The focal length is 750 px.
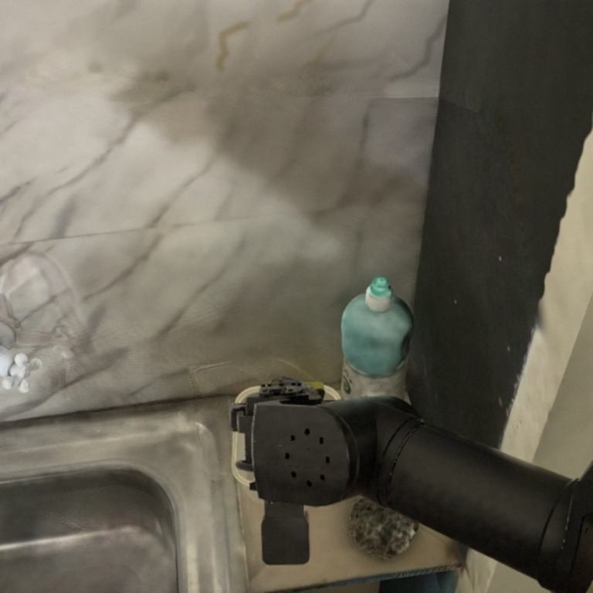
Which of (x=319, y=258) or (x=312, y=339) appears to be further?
(x=312, y=339)

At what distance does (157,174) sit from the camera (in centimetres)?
76.4

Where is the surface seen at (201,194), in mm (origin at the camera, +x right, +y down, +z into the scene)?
(-100, -108, 789)

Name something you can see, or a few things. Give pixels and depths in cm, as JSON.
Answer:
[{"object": "white tap handle", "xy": [16, 371], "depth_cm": 83.0}]

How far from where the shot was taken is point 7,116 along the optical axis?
697mm

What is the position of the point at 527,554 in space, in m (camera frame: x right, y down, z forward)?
(0.155, 0.173, 0.502)

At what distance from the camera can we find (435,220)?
0.806 metres

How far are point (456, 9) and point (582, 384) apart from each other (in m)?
0.345

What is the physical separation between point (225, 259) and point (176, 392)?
24.2 cm

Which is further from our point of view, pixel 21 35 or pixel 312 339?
pixel 312 339

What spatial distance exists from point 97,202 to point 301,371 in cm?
37.4

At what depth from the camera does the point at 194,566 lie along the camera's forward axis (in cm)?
86.5

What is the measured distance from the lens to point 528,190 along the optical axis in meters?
0.556

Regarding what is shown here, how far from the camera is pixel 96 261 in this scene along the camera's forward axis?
83.1 cm

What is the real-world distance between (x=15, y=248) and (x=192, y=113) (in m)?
0.250

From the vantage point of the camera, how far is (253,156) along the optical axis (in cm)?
76.5

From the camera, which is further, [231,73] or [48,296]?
[48,296]

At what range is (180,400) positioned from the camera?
3.343 ft
